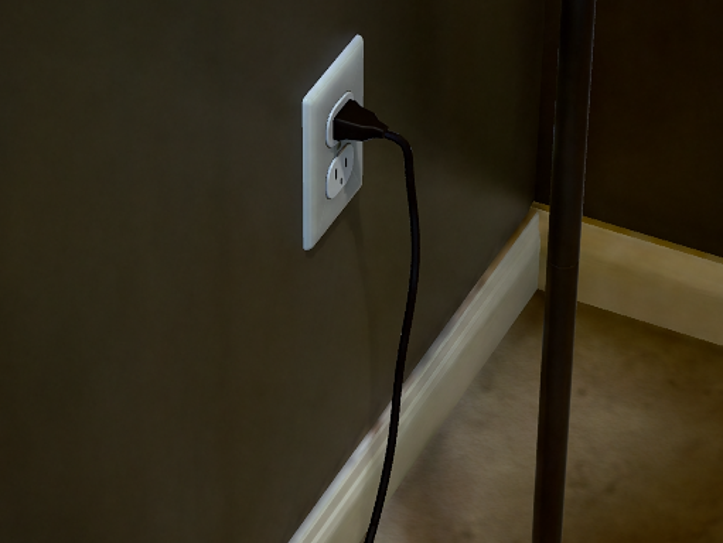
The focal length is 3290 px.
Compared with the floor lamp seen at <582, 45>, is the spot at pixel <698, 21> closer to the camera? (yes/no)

no

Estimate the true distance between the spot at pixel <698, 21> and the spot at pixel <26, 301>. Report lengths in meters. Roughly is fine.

0.7 m

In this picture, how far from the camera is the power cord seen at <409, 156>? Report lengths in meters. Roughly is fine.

1.8 m

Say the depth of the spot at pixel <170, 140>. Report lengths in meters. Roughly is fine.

1.7 m

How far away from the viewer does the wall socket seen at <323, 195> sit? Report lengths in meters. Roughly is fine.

1.9 m

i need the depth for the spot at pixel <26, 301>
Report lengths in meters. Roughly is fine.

1.6 m

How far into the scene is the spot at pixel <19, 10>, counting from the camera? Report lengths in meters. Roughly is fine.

1.5 m

